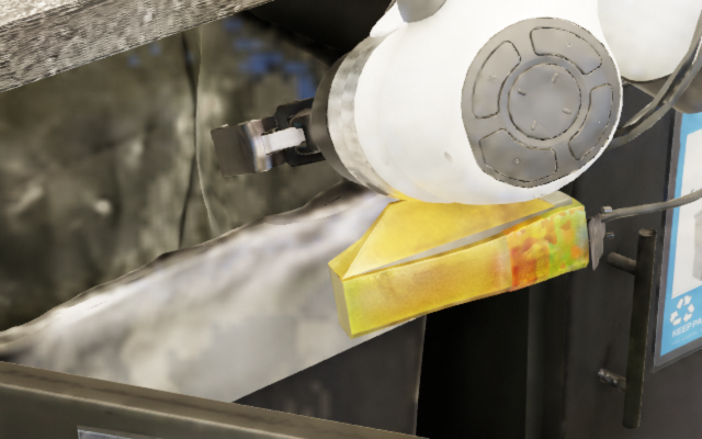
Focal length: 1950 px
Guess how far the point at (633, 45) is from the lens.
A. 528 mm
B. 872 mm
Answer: B
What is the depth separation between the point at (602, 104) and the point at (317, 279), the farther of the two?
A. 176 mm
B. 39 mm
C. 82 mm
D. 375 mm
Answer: D
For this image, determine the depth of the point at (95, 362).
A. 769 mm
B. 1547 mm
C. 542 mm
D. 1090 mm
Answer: D
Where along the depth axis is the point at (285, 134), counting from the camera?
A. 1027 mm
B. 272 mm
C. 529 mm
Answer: A
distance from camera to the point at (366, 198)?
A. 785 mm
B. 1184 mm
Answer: B
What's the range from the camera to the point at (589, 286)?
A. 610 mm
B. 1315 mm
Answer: B
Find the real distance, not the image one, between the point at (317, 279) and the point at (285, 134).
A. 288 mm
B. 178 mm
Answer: B
